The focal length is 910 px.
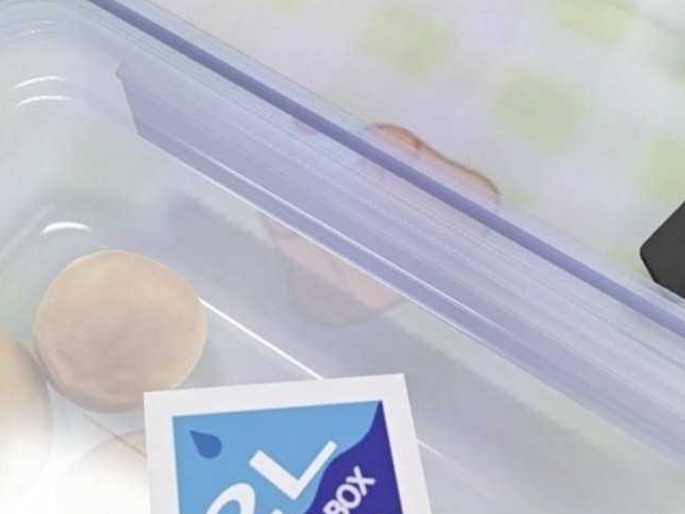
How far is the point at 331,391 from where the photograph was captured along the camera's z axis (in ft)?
0.447

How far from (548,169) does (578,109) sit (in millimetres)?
26

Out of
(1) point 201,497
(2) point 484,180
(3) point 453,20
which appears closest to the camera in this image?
(1) point 201,497

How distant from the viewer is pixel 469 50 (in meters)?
0.281

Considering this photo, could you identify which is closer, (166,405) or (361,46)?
(166,405)

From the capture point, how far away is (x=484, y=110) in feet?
0.889

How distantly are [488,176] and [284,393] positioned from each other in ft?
0.463

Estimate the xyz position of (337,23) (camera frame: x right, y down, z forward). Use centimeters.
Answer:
(-0.2, -7.2, 28.0)

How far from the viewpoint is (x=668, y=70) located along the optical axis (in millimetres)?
288

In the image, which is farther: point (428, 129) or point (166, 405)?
point (428, 129)

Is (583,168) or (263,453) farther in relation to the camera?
(583,168)

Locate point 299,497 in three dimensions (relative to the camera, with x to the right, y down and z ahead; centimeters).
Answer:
(-0.6, 3.4, 12.8)

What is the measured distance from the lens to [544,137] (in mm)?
269

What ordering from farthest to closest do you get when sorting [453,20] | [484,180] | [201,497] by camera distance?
[453,20]
[484,180]
[201,497]

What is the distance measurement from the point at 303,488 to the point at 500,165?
0.507ft

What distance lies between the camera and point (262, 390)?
0.135m

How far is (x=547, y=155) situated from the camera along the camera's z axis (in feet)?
0.873

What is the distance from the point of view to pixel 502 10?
0.955ft

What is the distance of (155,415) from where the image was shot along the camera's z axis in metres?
0.131

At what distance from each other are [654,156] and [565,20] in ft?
0.180

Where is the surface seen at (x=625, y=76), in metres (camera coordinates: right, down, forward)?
(0.088, -0.056, 0.284)
